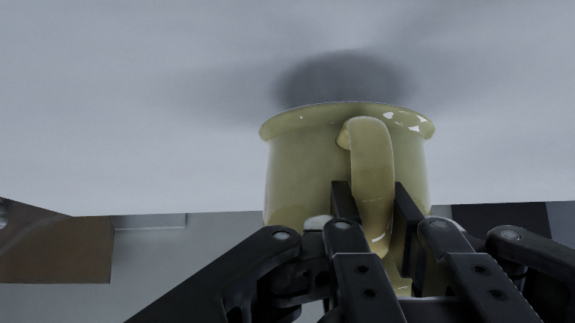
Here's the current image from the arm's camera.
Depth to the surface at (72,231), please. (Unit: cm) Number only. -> 151.9
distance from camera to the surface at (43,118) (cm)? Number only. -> 27.6
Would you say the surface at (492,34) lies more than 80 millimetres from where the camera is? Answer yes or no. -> yes
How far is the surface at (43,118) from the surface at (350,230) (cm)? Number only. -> 23.9
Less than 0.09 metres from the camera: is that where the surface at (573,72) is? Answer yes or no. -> no
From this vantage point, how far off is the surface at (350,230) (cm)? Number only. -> 12.4
